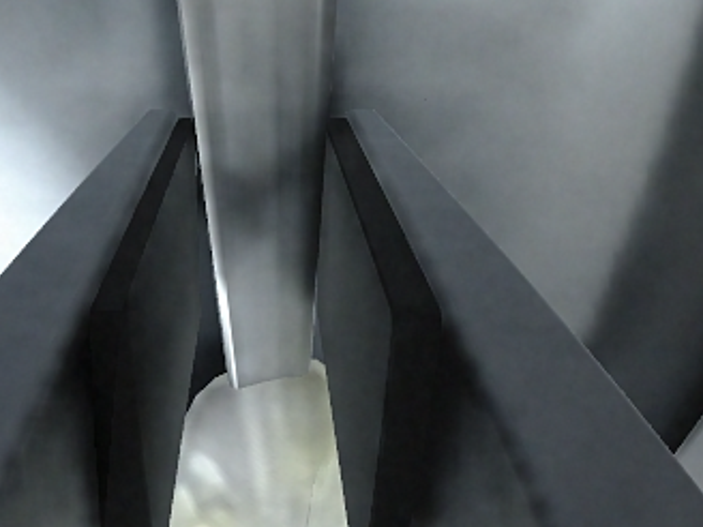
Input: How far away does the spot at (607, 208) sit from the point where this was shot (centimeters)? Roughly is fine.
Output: Roughly 12 cm.
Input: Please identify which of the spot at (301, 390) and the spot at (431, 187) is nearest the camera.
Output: Should be the spot at (431, 187).
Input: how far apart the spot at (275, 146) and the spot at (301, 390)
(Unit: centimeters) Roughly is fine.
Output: Straight line: 4 cm.
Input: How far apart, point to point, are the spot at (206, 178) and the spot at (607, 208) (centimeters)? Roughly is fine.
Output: Approximately 7 cm.
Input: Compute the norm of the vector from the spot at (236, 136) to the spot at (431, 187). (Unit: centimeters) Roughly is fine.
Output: Somewhere around 3 cm.
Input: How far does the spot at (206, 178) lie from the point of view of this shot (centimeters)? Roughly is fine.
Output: I'd say 8 cm.
